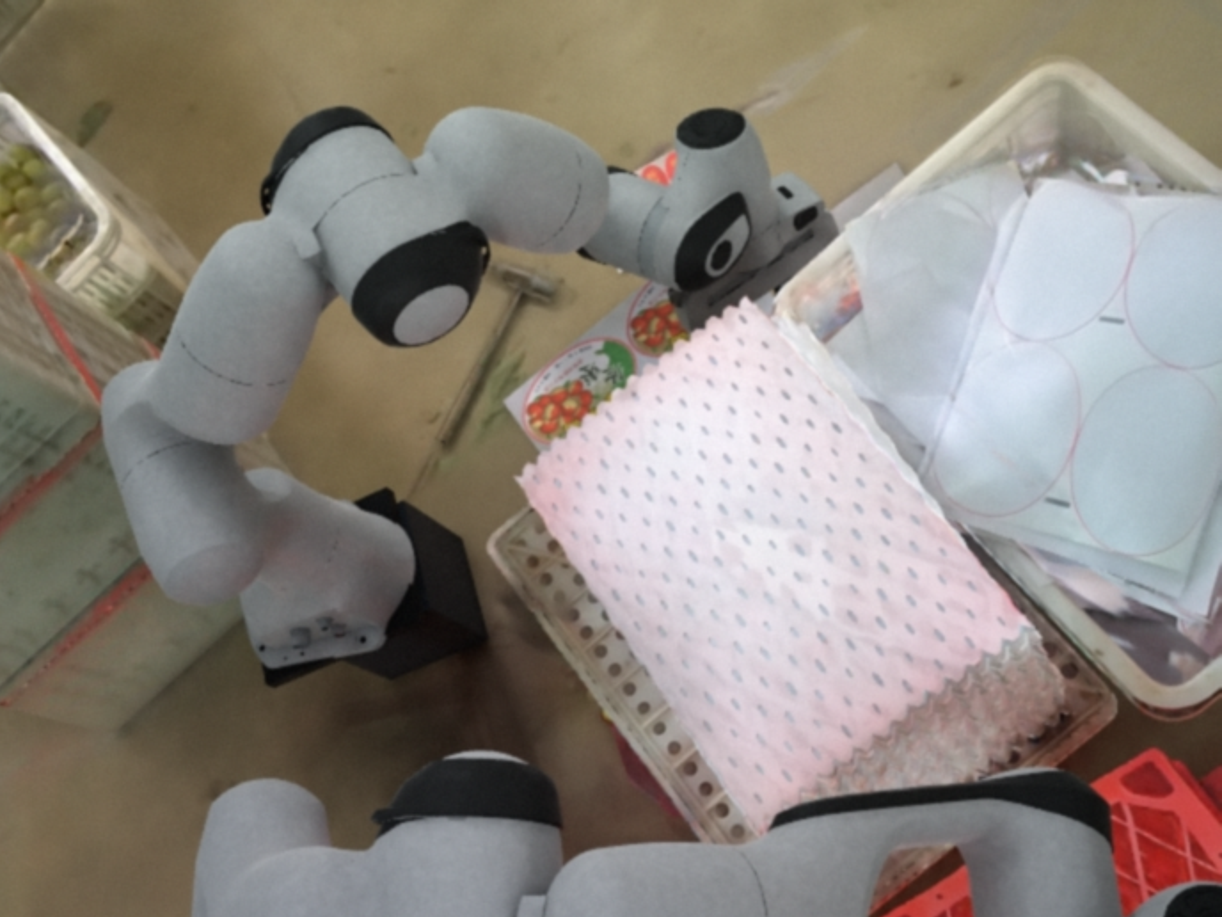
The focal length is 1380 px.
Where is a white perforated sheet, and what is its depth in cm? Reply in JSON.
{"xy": [856, 717], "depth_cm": 103.6}
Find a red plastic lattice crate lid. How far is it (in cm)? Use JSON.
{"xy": [956, 884], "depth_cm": 115.1}
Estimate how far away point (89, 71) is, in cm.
229.5
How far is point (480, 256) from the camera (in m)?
1.10
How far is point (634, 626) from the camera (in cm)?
112.7
